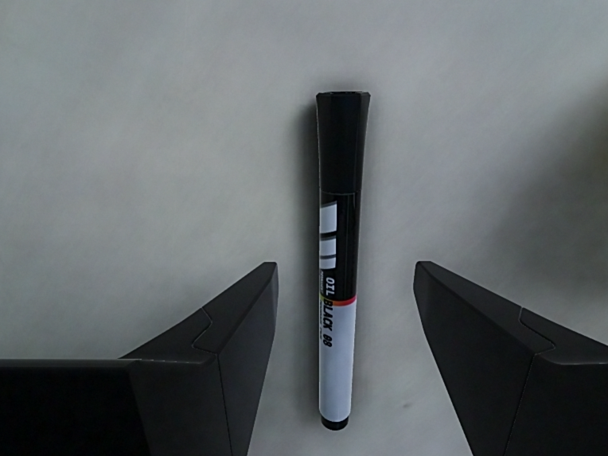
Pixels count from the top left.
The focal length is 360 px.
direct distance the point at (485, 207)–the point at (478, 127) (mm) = 30
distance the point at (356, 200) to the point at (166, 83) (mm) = 75
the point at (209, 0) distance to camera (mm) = 111
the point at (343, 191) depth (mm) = 118
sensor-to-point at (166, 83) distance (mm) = 120
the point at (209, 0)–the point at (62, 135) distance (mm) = 70
